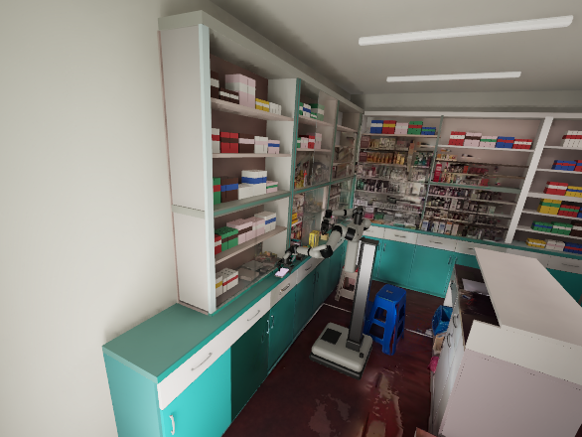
Q1. What's the straight distance from the counter door @ (199, 411) over to the blue plastic stool @ (395, 309)?
A1. approx. 6.3 ft

Q2. What is the distance between the camera and the point at (256, 361)?
A2. approx. 6.7 ft

Q3. Looking at this photo, what's the depth of the blue plastic stool @ (395, 309)?
A3. approx. 8.6 ft

Q4. In this picture, how far from the camera is the counter door @ (199, 411)?
A4. approx. 4.9 ft

Q5. Find the distance between the point at (507, 341) and the point at (64, 165).
A5. approx. 7.5 ft

Q6. Let me know the depth of the point at (507, 341).
A6. approx. 4.6 ft

Q7. Looking from the camera, how much further away is the point at (352, 280) than the point at (324, 250)?
A7. approx. 6.3 ft

